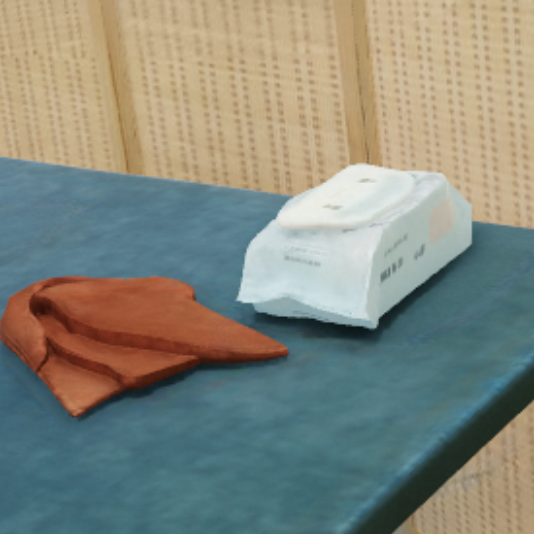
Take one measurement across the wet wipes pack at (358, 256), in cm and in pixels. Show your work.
True span: about 10.7 cm
Edges: (303, 193), (398, 302)
Span in the image = sqrt((398 - 303)^2 + (302 - 193)^2) = 145 px
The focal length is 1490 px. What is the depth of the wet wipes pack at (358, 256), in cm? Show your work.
Distance = focal length * true span / span in the image = 1490 * 10.7 / 145 = 110.0 cm
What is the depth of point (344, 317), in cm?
99.8
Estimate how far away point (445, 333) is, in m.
0.990
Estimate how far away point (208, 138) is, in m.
2.140
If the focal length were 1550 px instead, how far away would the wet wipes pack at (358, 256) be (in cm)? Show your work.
Distance = focal length * true span / span in the image = 1550 * 10.7 / 145 = 114.4 cm
